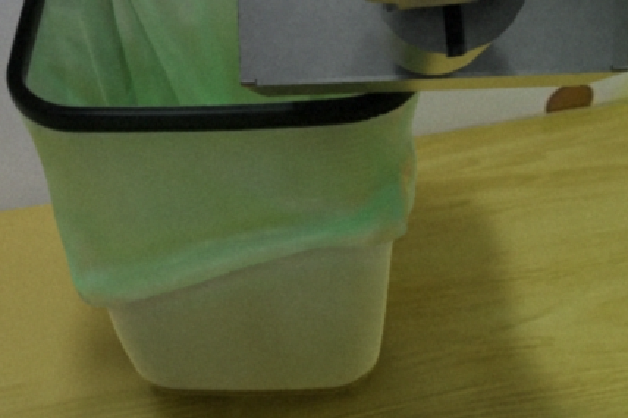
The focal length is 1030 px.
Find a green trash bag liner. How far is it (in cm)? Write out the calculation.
Location: (304, 192)
Opposite edges: (53, 208), (415, 192)
Size in the image = sqrt((415 - 53)^2 + (208 - 192)^2) = 362 px
Actual size: about 19.9 cm
Depth = focal length * actual size / size in the image = 1030 * 19.9 / 362 = 56.6 cm
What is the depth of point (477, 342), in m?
0.769
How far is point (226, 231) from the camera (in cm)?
56.6
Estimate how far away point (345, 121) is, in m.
0.505
